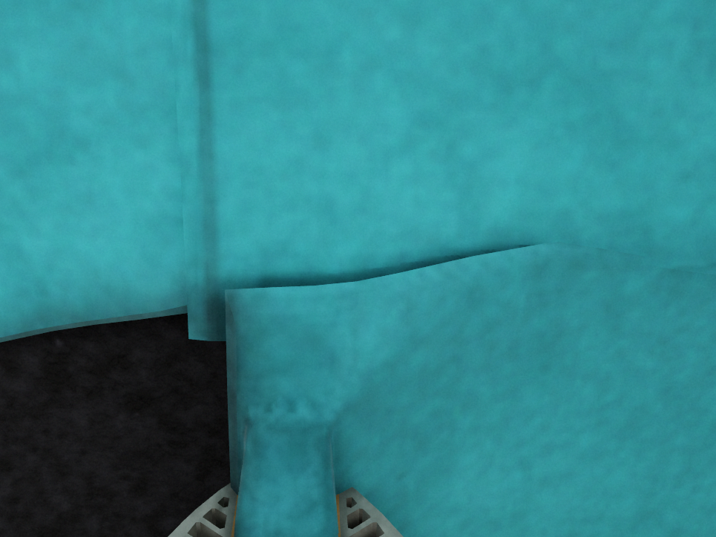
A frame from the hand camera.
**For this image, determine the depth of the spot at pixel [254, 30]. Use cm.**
It's about 9.5 cm away.

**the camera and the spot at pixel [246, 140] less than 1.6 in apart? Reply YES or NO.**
NO

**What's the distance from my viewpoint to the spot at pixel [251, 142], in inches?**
Close to 3.8 in.

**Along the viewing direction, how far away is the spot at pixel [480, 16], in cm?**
It's 9.9 cm away.

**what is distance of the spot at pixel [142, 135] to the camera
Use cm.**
The spot at pixel [142, 135] sits about 9.9 cm away.

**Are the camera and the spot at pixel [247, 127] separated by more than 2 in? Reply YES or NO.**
YES

